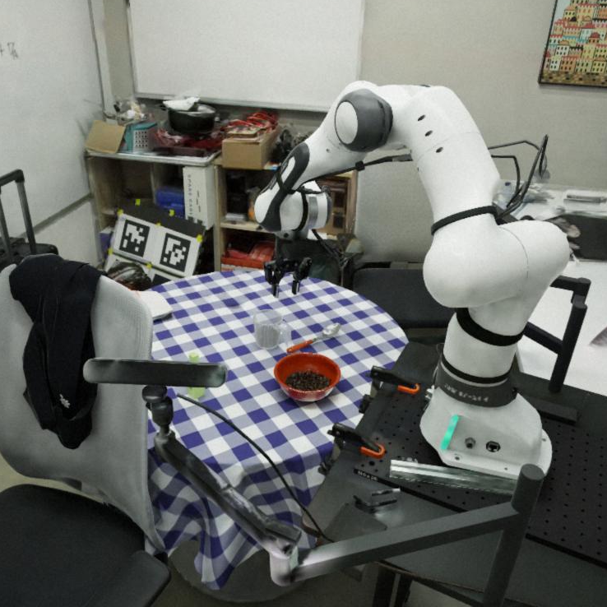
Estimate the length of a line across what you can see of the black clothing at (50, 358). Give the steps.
Real span ≈ 36.0 cm
Edge pixels: (44, 429), (60, 256)
Apparent span = √((60 − 44)² + (429 − 256)²) = 174 px
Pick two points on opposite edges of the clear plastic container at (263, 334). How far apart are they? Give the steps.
Real span ≈ 11.0 cm
Edge pixels: (271, 309), (271, 348)
Apparent span = 348 − 309 = 39 px
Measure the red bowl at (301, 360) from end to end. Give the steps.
Real span ≈ 15.9 cm
Edge pixels: (274, 376), (340, 376)
Apparent span = 340 − 274 = 66 px
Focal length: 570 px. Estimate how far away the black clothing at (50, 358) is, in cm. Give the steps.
Distance from the camera = focal length × real span ÷ apparent span = 570 × 36.0 ÷ 174 = 117.9 cm
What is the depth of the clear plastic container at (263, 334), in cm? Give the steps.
Distance from the camera = focal length × real span ÷ apparent span = 570 × 11.0 ÷ 39 = 160.8 cm
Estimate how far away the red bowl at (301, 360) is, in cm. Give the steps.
Distance from the camera = focal length × real span ÷ apparent span = 570 × 15.9 ÷ 66 = 137.3 cm
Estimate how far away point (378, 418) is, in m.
1.134
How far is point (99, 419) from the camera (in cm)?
121.3
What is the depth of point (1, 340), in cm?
124.9
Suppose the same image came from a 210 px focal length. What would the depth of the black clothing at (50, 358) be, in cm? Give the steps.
Distance from the camera = focal length × real span ÷ apparent span = 210 × 36.0 ÷ 174 = 43.4 cm
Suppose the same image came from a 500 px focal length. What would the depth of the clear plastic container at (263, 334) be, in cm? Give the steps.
Distance from the camera = focal length × real span ÷ apparent span = 500 × 11.0 ÷ 39 = 141.0 cm
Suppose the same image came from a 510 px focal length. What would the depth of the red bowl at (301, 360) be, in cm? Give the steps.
Distance from the camera = focal length × real span ÷ apparent span = 510 × 15.9 ÷ 66 = 122.9 cm
